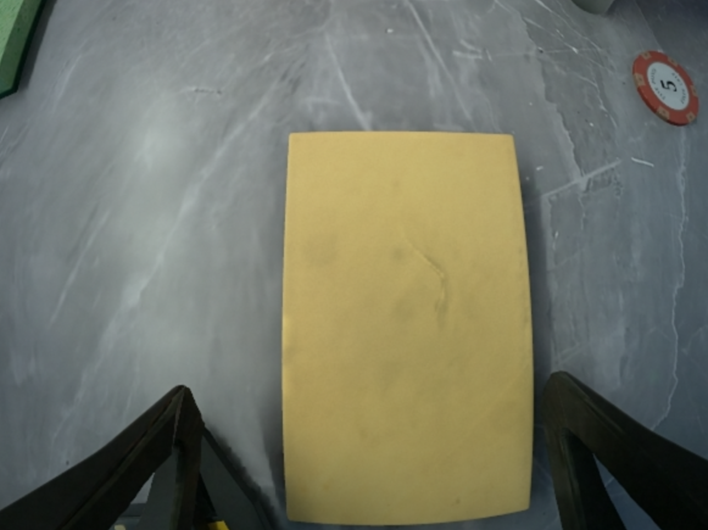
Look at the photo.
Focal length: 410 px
fingertip-to-light yellow cleaning sponge near (441, 233) displacement: Right by 2.0 cm, then up by 3.2 cm, then forward by 3.2 cm
the small round chip L-R distance from jaws: Right by 14.8 cm
remaining stroke from the gripper tips to the small round chip: 8.3 cm
the point at (390, 7) lateral offset from jaws: Right by 1.3 cm
